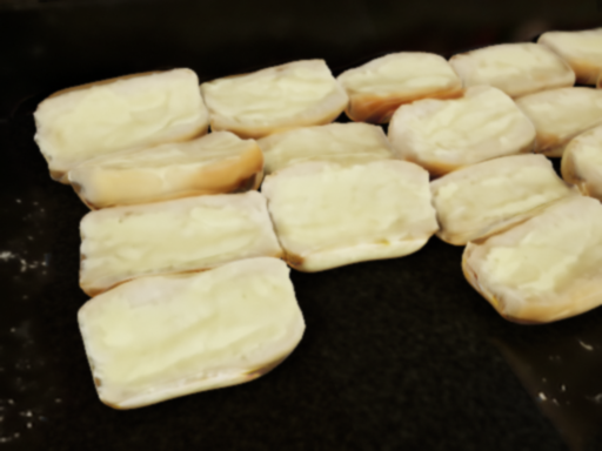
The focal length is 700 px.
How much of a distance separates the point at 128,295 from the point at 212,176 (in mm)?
115

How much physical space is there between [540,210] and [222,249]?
0.740 feet

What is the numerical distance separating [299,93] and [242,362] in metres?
0.274

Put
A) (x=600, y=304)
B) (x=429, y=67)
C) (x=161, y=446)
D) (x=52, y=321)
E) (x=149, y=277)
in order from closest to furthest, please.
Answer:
(x=161, y=446)
(x=149, y=277)
(x=52, y=321)
(x=600, y=304)
(x=429, y=67)

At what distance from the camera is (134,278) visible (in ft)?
1.282

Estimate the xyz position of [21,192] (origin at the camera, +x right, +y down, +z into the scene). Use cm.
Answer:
(-20.1, -2.4, 50.2)

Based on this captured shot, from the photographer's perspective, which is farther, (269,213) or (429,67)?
(429,67)

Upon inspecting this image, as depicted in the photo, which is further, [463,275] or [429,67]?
[429,67]

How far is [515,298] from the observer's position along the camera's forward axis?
0.425m

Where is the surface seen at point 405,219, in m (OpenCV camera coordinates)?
(0.071, -0.004, 0.477)

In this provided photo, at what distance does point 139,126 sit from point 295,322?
0.223 meters

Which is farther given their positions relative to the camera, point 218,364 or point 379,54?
point 379,54

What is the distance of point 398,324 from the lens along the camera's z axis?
440 millimetres

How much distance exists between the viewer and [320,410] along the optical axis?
39.0 cm

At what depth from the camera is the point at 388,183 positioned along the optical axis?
481mm

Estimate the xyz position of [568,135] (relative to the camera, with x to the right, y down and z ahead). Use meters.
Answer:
(0.218, -0.073, 0.567)

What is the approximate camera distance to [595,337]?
0.445m

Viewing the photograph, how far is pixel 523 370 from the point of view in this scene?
42.2cm

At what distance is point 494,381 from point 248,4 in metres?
0.356

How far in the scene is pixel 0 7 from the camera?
0.507 metres

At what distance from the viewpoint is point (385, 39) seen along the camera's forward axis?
647 mm

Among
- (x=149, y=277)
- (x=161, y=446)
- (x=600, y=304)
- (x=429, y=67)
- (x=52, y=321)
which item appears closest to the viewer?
(x=161, y=446)

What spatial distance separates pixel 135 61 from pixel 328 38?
6.77 inches
